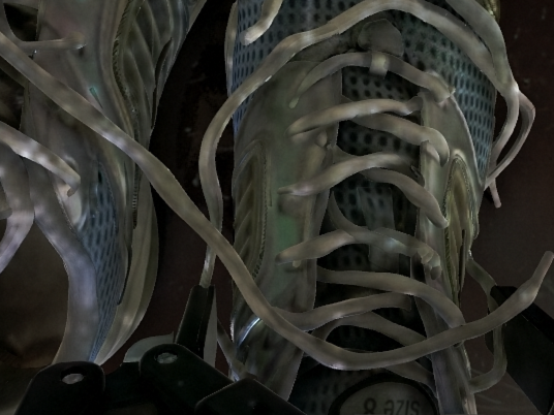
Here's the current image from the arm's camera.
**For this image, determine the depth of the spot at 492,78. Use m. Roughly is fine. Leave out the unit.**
0.16

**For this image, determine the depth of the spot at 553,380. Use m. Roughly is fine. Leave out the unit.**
0.12

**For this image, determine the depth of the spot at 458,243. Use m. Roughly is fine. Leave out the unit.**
0.16

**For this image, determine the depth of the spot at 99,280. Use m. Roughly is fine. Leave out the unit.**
0.13

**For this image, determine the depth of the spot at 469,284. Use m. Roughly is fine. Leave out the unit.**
0.23

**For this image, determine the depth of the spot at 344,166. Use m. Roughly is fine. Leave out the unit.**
0.13

